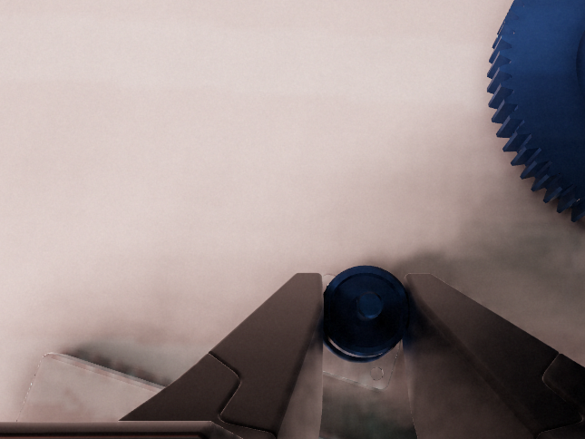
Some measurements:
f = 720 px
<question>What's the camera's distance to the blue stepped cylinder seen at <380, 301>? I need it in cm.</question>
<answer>9.7</answer>
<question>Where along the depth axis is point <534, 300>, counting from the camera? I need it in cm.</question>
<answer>13.4</answer>
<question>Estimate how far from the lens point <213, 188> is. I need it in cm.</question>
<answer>14.1</answer>
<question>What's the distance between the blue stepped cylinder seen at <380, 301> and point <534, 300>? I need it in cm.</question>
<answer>5.0</answer>
